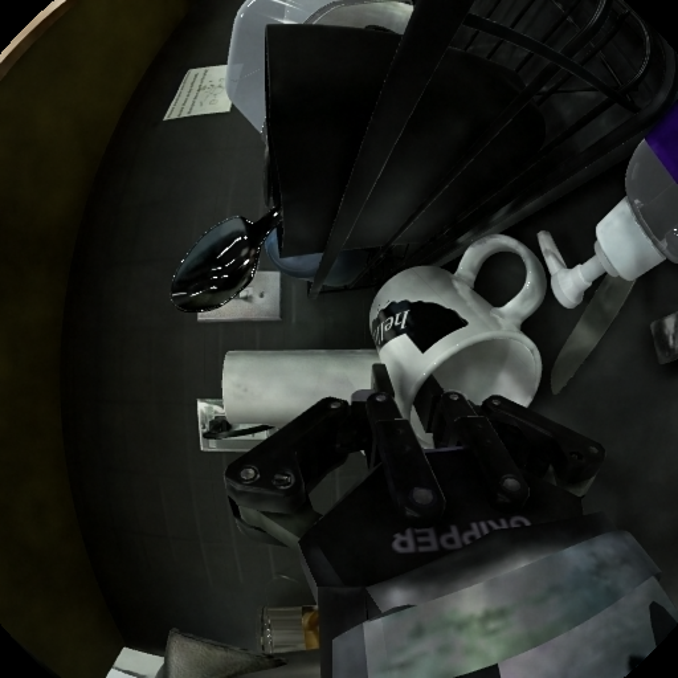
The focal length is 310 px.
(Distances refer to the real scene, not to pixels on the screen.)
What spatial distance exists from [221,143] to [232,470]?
50.6 cm

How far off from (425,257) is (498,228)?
5.02 inches

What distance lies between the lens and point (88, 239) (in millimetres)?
348

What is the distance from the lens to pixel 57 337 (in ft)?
1.035

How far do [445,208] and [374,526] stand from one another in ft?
0.507

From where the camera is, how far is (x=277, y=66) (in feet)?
0.200

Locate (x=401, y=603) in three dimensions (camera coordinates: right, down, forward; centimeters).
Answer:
(0.9, 3.9, 3.3)

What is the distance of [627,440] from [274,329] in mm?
363

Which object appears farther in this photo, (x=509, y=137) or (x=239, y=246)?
(x=239, y=246)

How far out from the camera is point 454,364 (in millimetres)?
233

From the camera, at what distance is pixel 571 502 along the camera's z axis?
6.2 centimetres

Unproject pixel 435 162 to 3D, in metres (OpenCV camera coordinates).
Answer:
(0.038, -0.069, 0.102)

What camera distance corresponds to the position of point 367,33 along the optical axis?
6.8 centimetres

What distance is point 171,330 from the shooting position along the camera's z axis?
35.7 cm

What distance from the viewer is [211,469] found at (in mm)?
342

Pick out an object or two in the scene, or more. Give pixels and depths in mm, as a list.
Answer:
- table knife (572, 358): 130 mm
- spoon (216, 268): 184 mm
- black dish rack (424, 25): 35 mm

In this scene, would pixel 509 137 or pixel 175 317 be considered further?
pixel 175 317
